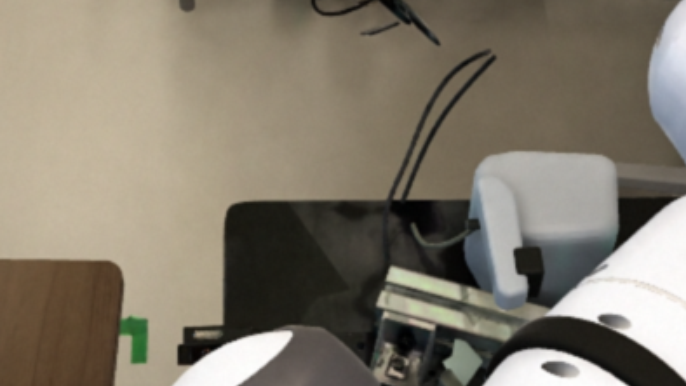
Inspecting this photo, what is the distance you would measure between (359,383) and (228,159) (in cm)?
164.2

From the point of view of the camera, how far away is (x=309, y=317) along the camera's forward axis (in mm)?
1100

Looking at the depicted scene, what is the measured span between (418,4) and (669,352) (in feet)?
6.246

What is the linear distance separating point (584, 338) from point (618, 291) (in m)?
0.034

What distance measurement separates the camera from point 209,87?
2282 millimetres

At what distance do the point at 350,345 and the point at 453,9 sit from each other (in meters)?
1.406

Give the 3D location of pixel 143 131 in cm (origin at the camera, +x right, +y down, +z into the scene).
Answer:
(-30.4, -9.4, 222.5)

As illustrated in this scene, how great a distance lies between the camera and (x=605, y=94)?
228.6 centimetres

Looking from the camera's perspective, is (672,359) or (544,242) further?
(544,242)

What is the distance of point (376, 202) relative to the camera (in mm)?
1171

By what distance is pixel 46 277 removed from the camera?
1.191m

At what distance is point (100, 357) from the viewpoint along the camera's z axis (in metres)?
1.145

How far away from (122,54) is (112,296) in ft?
3.918

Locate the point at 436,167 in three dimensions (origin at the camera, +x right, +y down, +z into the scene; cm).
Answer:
(13.9, -3.8, 218.9)

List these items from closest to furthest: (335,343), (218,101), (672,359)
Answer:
(672,359) → (335,343) → (218,101)

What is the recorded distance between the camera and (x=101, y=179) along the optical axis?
7.100ft

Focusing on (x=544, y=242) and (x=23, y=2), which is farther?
(x=23, y=2)

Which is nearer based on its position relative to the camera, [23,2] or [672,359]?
[672,359]

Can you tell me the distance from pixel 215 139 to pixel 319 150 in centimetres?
16.0

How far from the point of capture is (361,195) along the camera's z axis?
84.78 inches

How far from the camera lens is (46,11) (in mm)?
2382

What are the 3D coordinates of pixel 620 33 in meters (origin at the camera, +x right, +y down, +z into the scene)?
(0.449, -0.258, 2.369)

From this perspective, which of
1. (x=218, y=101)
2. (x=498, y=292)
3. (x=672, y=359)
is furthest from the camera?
(x=218, y=101)
